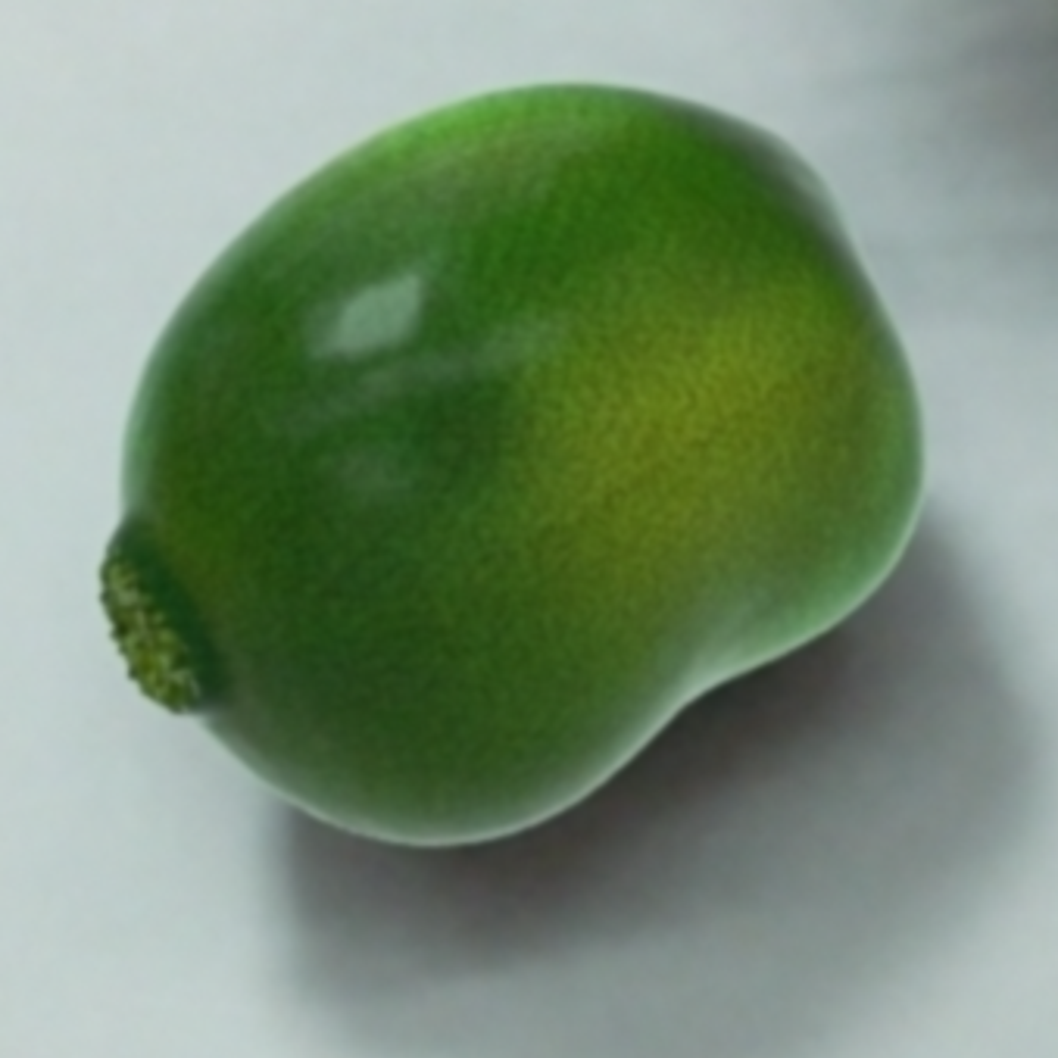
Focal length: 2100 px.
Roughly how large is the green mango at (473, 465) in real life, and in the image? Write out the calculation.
True span ≈ 7.9 cm
Edge pixels: (140, 695), (845, 210)
Apparent span = √((845 − 140)² + (695 − 210)²) = 856 px
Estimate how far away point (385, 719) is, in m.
0.175
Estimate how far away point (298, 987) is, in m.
0.199
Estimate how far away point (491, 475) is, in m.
0.171
